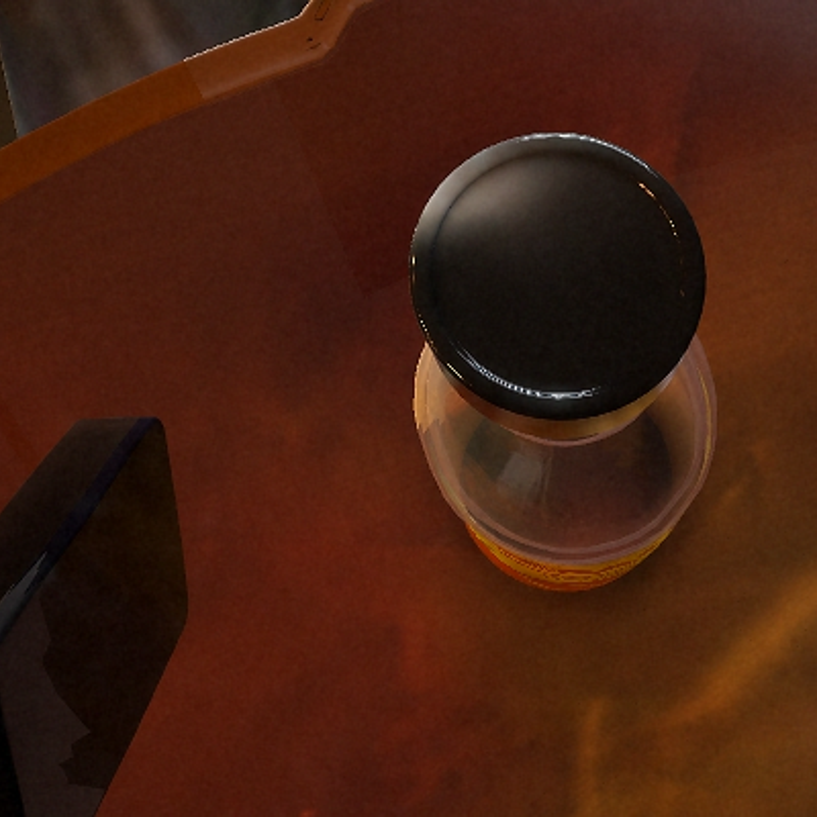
**how much to move the arm left or right and up or down so it lines up with point (x=487, y=193)**
Left by 1.2cm, up by 1.7cm

**How big is the sideways gap from the hand to point (x=530, y=397), and which way?**
Left by 0.6cm

**Straight-line distance, gripper fingertips to point (x=7, y=152)?**
31.0cm

**Suppose you drive the end effector forward by 4cm. Would you still come up short of point (x=530, y=397)?**
No

**What is the remaining forward travel for the fingers to reach point (x=487, y=193)?**
3.9cm

